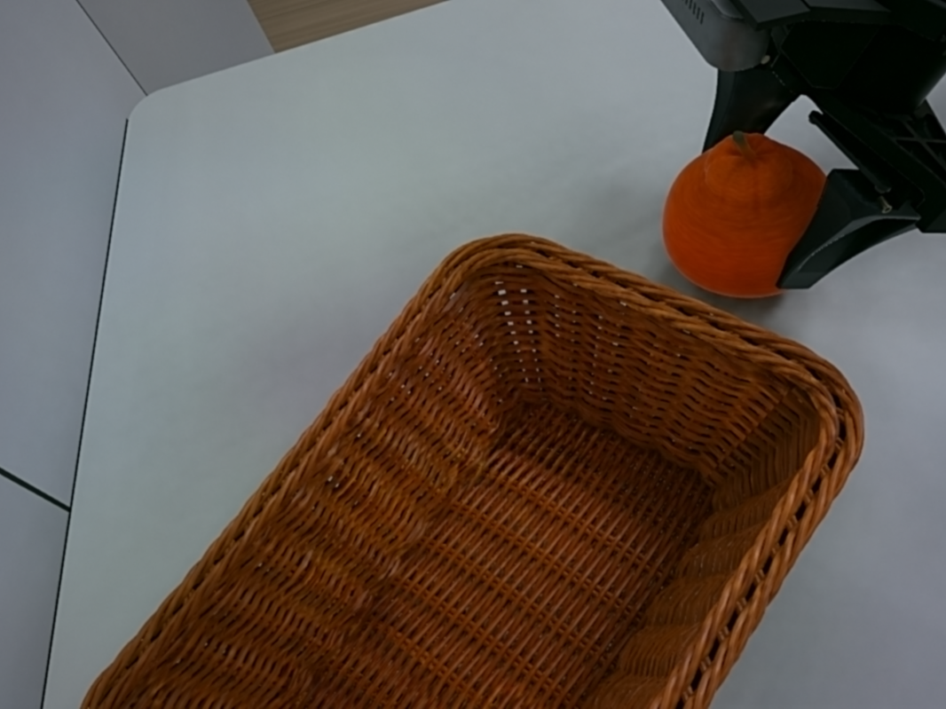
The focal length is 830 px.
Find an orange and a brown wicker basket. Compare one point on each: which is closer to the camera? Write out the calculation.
Orange: at (726, 220), depth ≈ 40.1 cm
Brown wicker basket: at (789, 426), depth ≈ 33.7 cm
Depths: 33.7 < 40.1
Answer: brown wicker basket
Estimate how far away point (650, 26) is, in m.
0.58
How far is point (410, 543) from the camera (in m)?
0.41
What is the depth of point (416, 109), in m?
0.60
